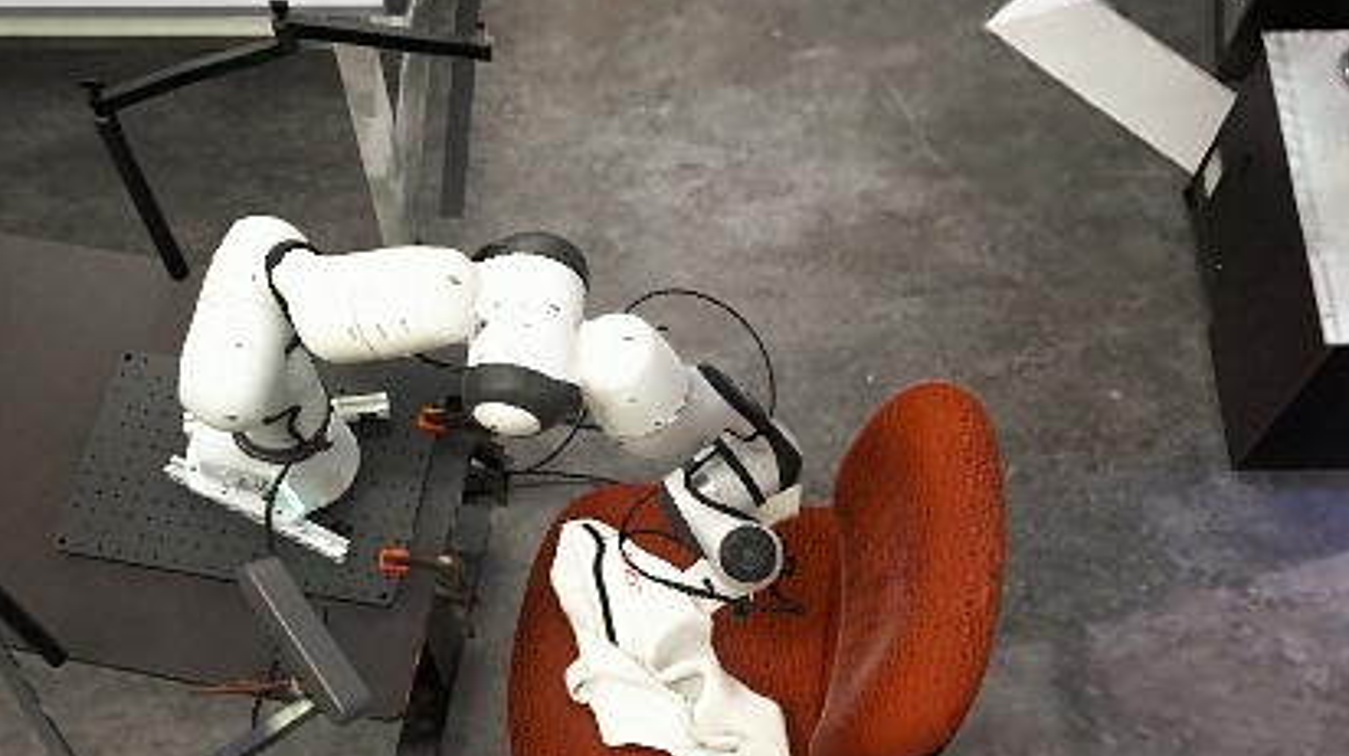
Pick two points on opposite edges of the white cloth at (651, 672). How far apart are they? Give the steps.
Actual size ≈ 20.9 cm
Opposite edges: (596, 715), (713, 624)
Size in pixels = √((713 − 596)² + (715 − 624)²) = 148 px
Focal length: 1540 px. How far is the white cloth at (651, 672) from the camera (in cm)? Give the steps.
Depth = focal length × actual size ÷ size in pixels = 1540 × 20.9 ÷ 148 = 217.5 cm
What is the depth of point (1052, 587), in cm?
272.2
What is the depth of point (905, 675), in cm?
171.0
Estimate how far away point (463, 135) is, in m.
3.175
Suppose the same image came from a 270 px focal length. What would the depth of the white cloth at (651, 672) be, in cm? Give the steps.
Depth = focal length × actual size ÷ size in pixels = 270 × 20.9 ÷ 148 = 38.1 cm
